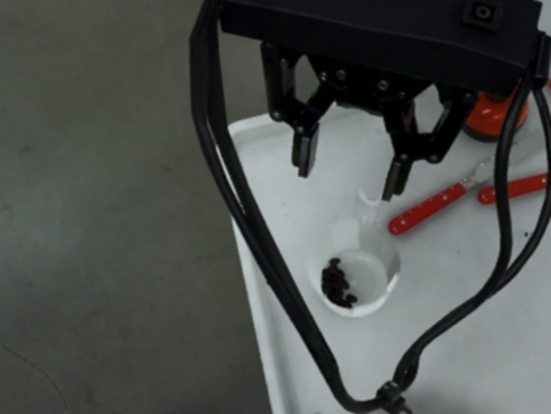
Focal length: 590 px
The clear measuring jug seen at (372, 281) lies at roughly 0.577m from the camera.
The surface at (488, 271) lies at roughly 0.568m from the camera.
The red handled knife seen at (398, 223) lies at roughly 0.585m from the camera.
The surface at (217, 253) lies at roughly 1.386m from the camera.
The surface at (524, 243) lies at roughly 0.573m from the camera.
The surface at (101, 92) lies at roughly 1.588m from the camera.
distance from the red handled knife seen at (398, 223) to the clear measuring jug seen at (372, 281) is roughly 0.063m
Measured from the camera, the surface at (513, 351) is 0.540m away.
